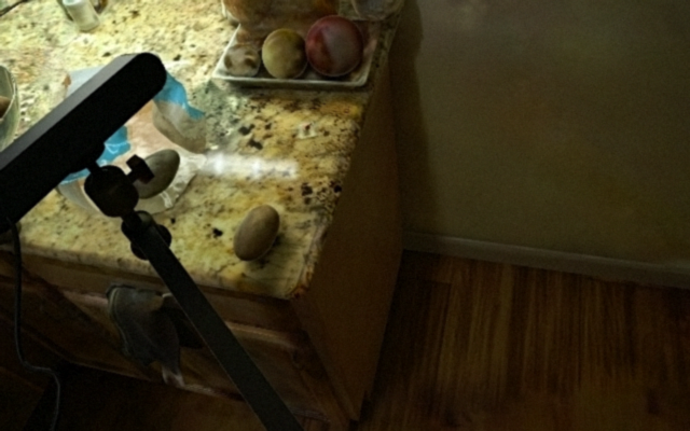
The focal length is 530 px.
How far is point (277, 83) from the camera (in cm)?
90.6
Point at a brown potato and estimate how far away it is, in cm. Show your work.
Position in the image: (252, 237)
Opposite edges: (240, 259), (271, 207)
Span in the image = √((271 − 240)² + (259 − 207)²) = 61 px
Actual span ≈ 8.2 cm
Distance from the camera = focal length × actual span ÷ span in the image = 530 × 8.2 ÷ 61 = 71.2 cm
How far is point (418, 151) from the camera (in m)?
1.383
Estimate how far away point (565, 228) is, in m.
1.492
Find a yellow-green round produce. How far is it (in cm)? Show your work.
Position in the image: (283, 61)
Opposite edges: (285, 29), (285, 79)
Span in the image = 79 − 29 = 50 px
Actual span ≈ 8.0 cm
Distance from the camera = focal length × actual span ÷ span in the image = 530 × 8.0 ÷ 50 = 84.8 cm
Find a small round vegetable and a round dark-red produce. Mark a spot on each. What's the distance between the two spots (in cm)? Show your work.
Small round vegetable: pixel (245, 66), depth ≈ 89.5 cm
Round dark-red produce: pixel (328, 40), depth ≈ 83.7 cm
Difference across the image ≈ 14.4 cm
Depth difference = 89.5 − 83.7 = 5.8 cm
Straight-line distance = √(difference across the image² + depth difference²) = √(14.4² + 5.8²) = 15.5 cm
